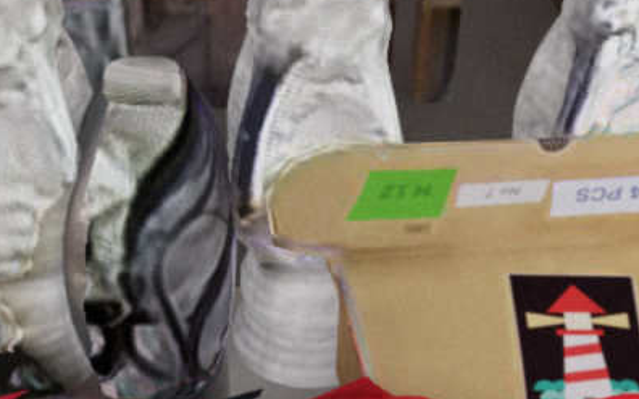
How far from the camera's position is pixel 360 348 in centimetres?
85.4

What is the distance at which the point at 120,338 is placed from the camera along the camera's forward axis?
2.883 feet

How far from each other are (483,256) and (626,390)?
13.0 cm

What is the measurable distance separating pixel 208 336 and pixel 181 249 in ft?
0.23

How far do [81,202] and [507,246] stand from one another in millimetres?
275

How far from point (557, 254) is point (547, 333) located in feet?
0.21

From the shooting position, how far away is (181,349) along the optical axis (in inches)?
34.95

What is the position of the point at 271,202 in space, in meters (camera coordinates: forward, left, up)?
(0.884, 0.030, -0.002)

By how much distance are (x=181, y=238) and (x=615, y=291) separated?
27.9 centimetres

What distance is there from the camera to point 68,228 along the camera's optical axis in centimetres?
87.4

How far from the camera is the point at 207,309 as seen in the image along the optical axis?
2.891 feet

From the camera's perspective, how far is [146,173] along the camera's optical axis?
0.85 m

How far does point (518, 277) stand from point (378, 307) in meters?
0.09

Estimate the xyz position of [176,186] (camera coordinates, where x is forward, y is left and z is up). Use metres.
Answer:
(0.856, 0.088, 0.008)

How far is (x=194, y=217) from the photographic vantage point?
0.86 meters

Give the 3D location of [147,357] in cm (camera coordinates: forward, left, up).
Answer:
(89.3, 11.1, -10.2)

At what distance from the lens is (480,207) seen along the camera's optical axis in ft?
2.93

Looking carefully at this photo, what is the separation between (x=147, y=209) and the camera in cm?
85.2
